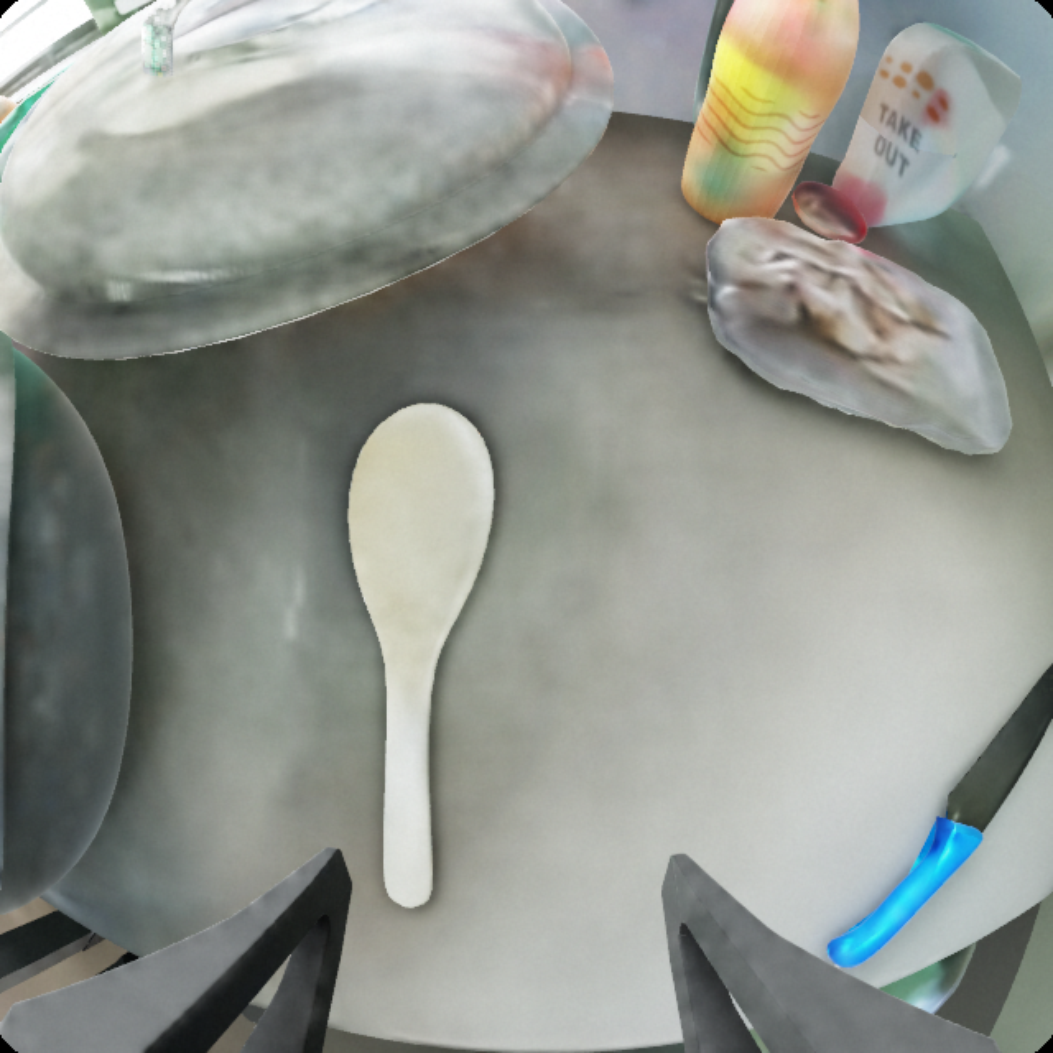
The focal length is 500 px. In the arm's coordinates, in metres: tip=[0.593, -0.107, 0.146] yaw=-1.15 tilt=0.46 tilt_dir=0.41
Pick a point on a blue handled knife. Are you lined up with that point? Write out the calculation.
Blue handled knife: pixel (997, 785)
Going straight down, the gripper lands at: (516, 745)
Error right in the picture ≈ 0.341 m
Error up in the picture ≈ -0.079 m
Picture right, in the arm's axes = (cos(yaw), sin(yaw)) = (cos(-1.15), sin(-1.15)) = (0.408, -0.913)
Picture up, in the arm's axes = (-sin(yaw), cos(yaw)) = (0.913, 0.408)
Move = error right * picture right + error up * picture up = 0.341 * (0.408, -0.913) + (-0.079) * (0.913, 0.408) = (0.067, -0.344) m
Goal = tip + move = (0.593, -0.107) + (0.067, -0.344) = (0.660, -0.451) m
Distance to move = sqrt(0.067^2 + (-0.344)^2) = 0.350 m
Lined up (within 0.02 m)? 0.350 >= 0.02, so no
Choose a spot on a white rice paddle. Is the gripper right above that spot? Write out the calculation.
White rice paddle: pixel (398, 515)
Going straight down, the gripper lands at: (516, 745)
Error right in the picture ≈ -0.062 m
Error up in the picture ≈ 0.119 m
Picture right, in the arm's axes = (cos(yaw), sin(yaw)) = (cos(-1.15), sin(-1.15)) = (0.408, -0.913)
Picture up, in the arm's axes = (-sin(yaw), cos(yaw)) = (0.913, 0.408)
Move = error right * picture right + error up * picture up = -0.062 * (0.408, -0.913) + 0.119 * (0.913, 0.408) = (0.083, 0.105) m
Goal = tip + move = (0.593, -0.107) + (0.083, 0.105) = (0.676, -0.002) m
Distance to move = sqrt(0.083^2 + 0.105^2) = 0.134 m
Lined up (within 0.02 m)? 0.134 >= 0.02, so no
